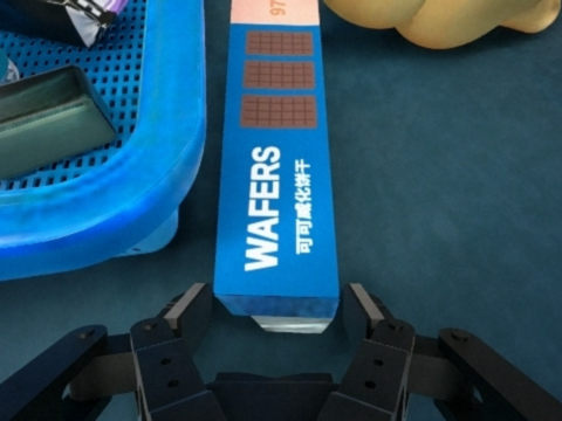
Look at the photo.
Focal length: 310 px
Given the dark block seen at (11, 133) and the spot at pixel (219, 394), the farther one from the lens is the dark block seen at (11, 133).
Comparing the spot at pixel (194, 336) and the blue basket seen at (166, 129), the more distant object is the spot at pixel (194, 336).
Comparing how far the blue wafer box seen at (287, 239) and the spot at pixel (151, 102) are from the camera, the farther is the blue wafer box seen at (287, 239).
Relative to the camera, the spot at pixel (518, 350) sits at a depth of six inches.
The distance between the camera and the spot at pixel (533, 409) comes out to three inches.
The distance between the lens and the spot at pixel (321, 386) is three inches.
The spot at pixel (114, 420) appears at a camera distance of five inches.
